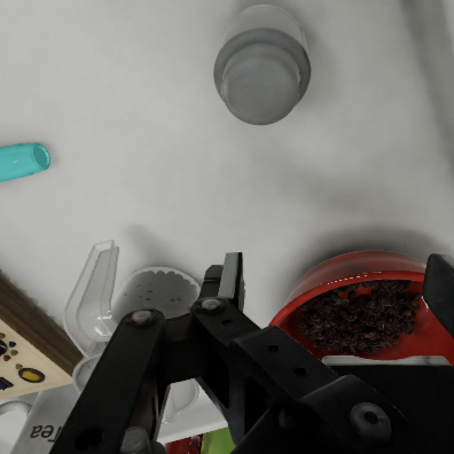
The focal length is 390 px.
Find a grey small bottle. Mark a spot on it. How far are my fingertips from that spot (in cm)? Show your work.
Where the fingertips would meet: pixel (330, 264), depth ~ 16.8 cm
Grey small bottle: pixel (257, 77), depth ~ 15.0 cm
Ahead = object depth - fingertip depth = 15.0 - 16.8 = -1.8 cm
Right of the fingertips ~ -3.1 cm
Down from the fingertips ~ -7.5 cm
Straight-line distance = sqrt(ahead**2 + right**2 + down**2) = sqrt((-1.8)**2 + (-3.1)**2 + (-7.5)**2) = 8.3 cm
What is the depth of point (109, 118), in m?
0.235
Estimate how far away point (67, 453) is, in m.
0.067
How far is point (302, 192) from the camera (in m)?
0.265
